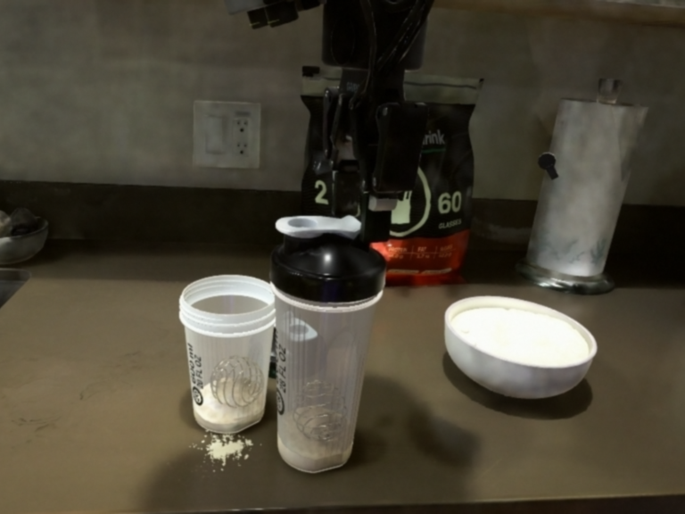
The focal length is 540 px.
Prompt: How far into the scene is the clear shaker at (334,382), counting from the camera? Answer in centimetres. Leave out the unit.
Response: 44.0

Prompt: Which of the two, the white paper towel roll at (592,141) or pixel (413,441), is further from the camera?
Response: white paper towel roll at (592,141)

Prompt: Give an estimate of the distance between the open shaker without lid at (229,372) and the black lid at (304,264). Answer in centimetres. Leave out the unit.
Response: 14.5

Prompt: Calculate the distance from pixel (118,362) to the clear shaker at (334,382). Answer in centimetres. Leave out the unit.
Response: 30.4

Prompt: i need the depth for the open shaker without lid at (229,372)
Answer in centimetres. Leave out the unit.
Response: 48.2

